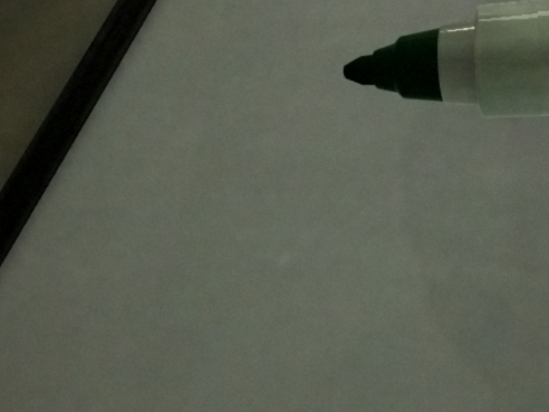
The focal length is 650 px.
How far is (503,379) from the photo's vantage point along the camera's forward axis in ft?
0.505

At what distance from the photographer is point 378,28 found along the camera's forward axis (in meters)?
0.197

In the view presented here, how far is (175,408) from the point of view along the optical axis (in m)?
0.170

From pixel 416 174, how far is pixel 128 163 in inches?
3.30

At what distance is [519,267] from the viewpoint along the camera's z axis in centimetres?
16.2

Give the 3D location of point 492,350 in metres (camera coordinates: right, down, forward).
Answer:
(0.054, 0.035, 0.157)

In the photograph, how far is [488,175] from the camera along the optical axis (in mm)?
172

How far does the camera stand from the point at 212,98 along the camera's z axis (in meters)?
0.200

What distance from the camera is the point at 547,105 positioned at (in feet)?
0.294

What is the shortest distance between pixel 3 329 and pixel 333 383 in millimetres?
90

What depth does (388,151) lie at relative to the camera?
181 millimetres

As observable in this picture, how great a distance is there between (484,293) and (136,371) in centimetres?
9.1

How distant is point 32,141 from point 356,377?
11.8 cm

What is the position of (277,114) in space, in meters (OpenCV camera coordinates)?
(0.001, -0.027, 0.193)

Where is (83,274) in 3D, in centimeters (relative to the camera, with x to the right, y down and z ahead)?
(-5.1, 1.8, 18.9)

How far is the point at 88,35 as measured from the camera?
23.4 cm

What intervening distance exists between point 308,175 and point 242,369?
54 millimetres
